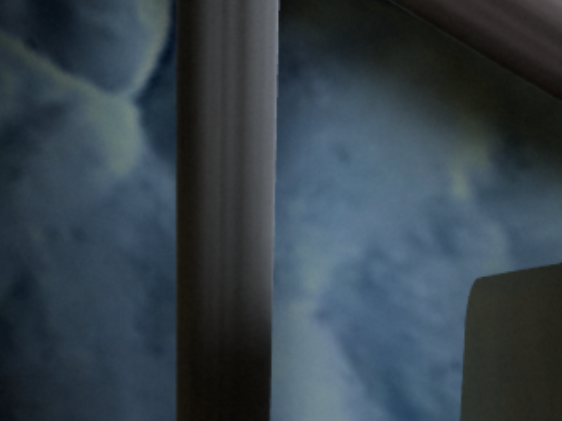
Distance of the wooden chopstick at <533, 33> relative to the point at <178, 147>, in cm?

2.6 cm

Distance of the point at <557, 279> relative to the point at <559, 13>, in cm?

2.7 cm

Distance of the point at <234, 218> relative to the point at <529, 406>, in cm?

2.4 cm

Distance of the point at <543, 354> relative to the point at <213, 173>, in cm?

2.6 cm

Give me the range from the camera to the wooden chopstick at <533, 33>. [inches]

3.6 in

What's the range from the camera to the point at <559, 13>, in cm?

9.2 cm

